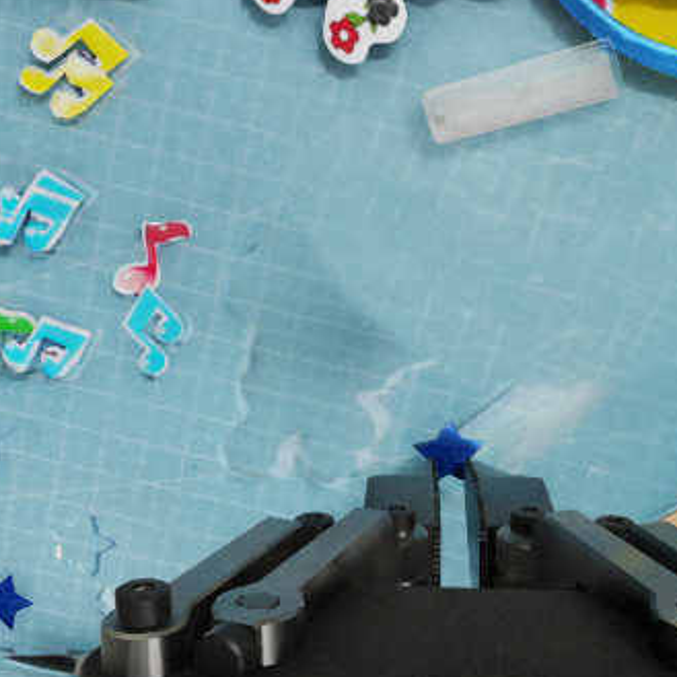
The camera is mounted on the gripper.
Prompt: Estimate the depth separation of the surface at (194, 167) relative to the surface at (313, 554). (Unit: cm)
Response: about 11.3 centimetres

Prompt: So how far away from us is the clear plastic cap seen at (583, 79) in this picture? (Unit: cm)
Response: about 23.6 centimetres

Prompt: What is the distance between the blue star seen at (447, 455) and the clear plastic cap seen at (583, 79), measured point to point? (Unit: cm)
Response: about 8.6 centimetres

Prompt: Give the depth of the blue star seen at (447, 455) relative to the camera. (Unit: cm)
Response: about 23.4 centimetres

